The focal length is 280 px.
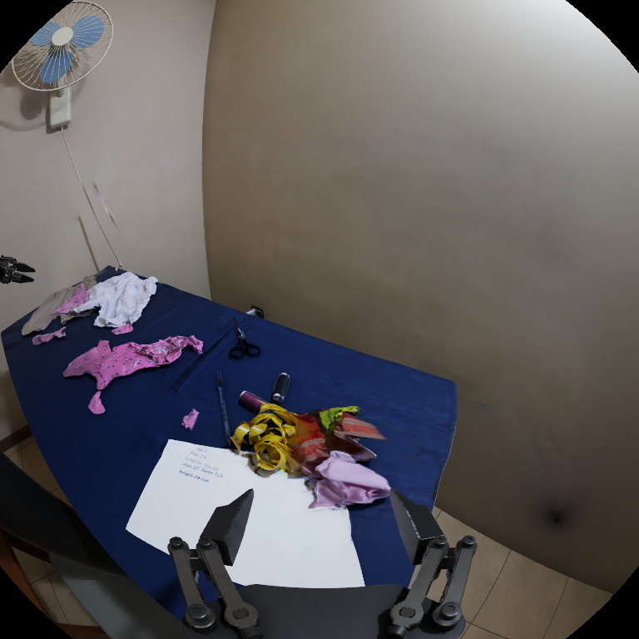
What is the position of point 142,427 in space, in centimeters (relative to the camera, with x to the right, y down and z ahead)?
(-30.2, 18.4, 38.4)

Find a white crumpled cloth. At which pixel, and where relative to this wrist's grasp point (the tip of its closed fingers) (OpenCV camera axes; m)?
(122,298), offset (-0.585, -0.175, 0.521)

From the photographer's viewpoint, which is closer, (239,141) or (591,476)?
(591,476)

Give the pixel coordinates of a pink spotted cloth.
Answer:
(98, 363)

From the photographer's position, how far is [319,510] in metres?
0.307

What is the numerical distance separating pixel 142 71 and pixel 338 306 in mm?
1413

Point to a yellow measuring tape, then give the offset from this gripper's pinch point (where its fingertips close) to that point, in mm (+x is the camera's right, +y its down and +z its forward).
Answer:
[287, 429], offset (-49, 52, 231)

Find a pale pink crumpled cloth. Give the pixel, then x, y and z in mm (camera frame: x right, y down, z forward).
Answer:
(334, 491), at (19, 226, 318)

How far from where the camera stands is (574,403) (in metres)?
0.455

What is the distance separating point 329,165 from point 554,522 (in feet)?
4.641

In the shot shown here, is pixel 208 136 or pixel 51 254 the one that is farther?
pixel 208 136

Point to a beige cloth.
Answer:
(37, 323)

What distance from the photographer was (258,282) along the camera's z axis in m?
1.201

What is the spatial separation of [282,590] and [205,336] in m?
0.589

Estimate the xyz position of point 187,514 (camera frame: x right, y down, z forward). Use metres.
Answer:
(-0.177, 0.261, 0.279)

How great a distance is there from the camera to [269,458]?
1.216 ft

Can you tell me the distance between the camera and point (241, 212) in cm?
111.0

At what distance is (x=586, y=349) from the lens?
411 mm

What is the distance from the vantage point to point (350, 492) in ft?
1.018

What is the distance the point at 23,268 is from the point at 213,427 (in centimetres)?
65.8

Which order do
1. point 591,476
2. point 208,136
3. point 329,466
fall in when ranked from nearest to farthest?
point 329,466 < point 591,476 < point 208,136

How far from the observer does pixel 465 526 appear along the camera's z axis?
0.816 m
